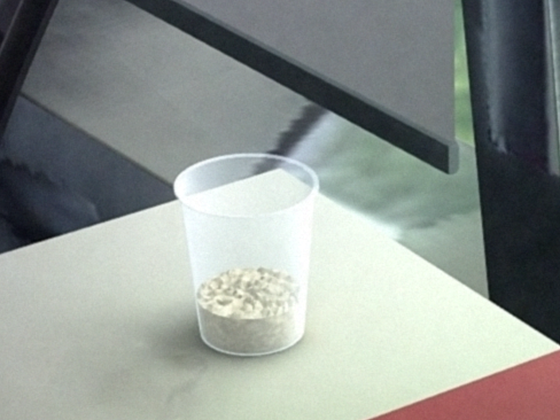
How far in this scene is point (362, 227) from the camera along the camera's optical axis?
1792 millimetres

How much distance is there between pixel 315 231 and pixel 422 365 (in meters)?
0.18

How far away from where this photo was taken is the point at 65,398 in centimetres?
162.0

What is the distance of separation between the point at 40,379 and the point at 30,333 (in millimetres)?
53

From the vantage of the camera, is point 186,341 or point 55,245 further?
point 55,245

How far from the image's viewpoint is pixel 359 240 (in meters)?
1.78

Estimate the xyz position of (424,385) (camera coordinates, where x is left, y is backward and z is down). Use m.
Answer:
(-0.078, -1.621, 0.094)

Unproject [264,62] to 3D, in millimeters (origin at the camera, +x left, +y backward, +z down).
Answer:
(12, -2362, -116)

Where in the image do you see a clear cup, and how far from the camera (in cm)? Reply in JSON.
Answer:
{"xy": [250, 238], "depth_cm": 161.5}

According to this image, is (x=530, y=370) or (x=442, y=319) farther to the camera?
(x=442, y=319)

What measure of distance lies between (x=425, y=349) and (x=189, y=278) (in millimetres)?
161

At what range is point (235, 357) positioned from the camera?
165.5 centimetres

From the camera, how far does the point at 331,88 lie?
7.523ft

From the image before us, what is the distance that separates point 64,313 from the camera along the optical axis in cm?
170.7

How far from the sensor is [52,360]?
1.66 metres

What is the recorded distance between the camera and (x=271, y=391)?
1.62m

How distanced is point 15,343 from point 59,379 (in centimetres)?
5.0

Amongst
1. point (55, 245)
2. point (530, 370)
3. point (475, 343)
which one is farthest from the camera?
point (55, 245)
